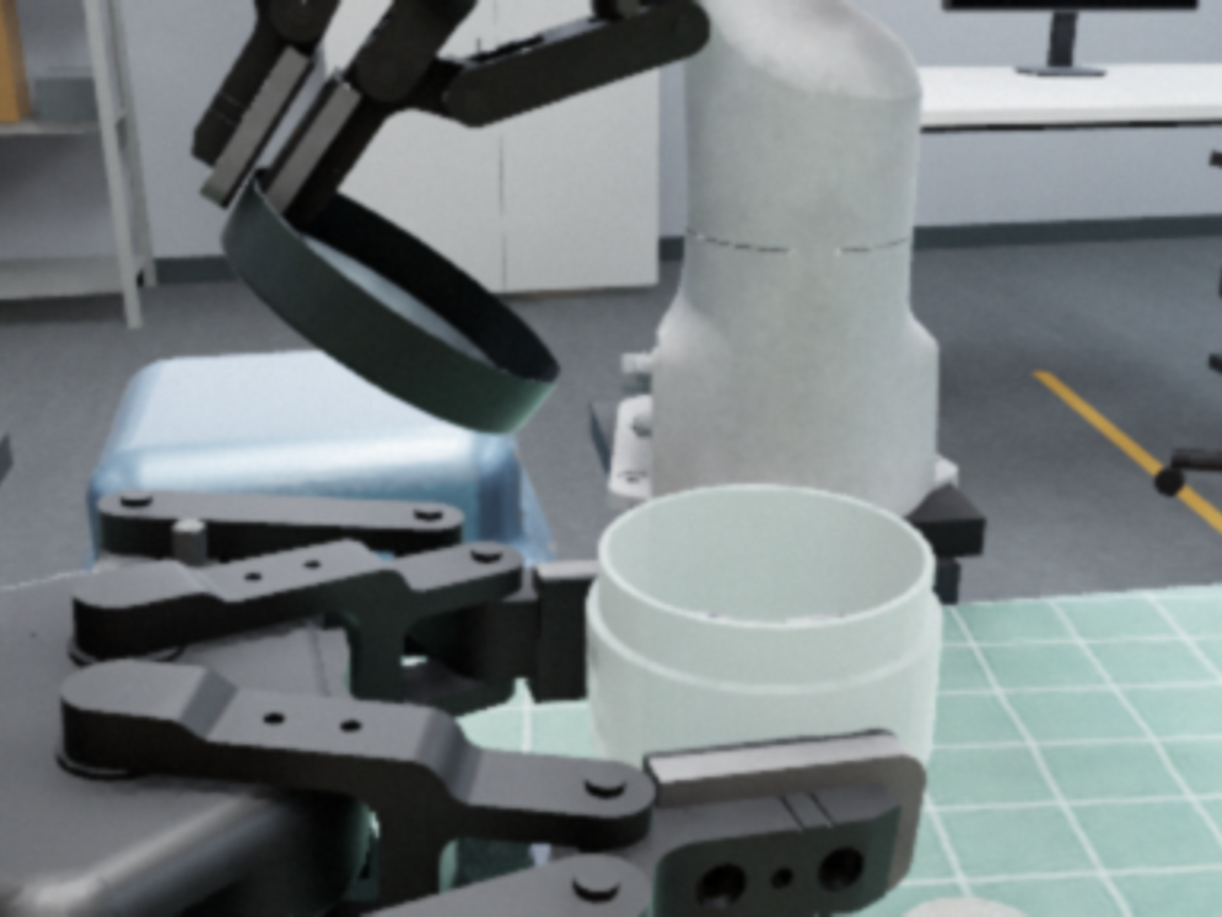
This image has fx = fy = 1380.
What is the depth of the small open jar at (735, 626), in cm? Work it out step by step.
True span ≈ 5.0 cm
Opposite edges: (585, 628), (941, 624)
Span in the image = √((941 - 585)² + (628 - 624)²) = 356 px
Depth = focal length × true span / span in the image = 1380 × 5.0 / 356 = 19.4 cm
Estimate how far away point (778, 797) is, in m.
0.174
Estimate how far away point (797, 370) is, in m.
0.642
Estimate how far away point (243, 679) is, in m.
0.180
